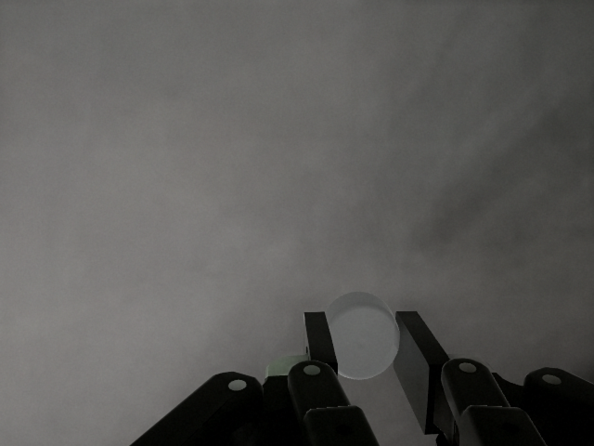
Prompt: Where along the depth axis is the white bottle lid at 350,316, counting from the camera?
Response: 6.2 in

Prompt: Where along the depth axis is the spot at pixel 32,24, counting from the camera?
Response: 6.6 in

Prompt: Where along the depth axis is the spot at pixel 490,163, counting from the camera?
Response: 7.5 in

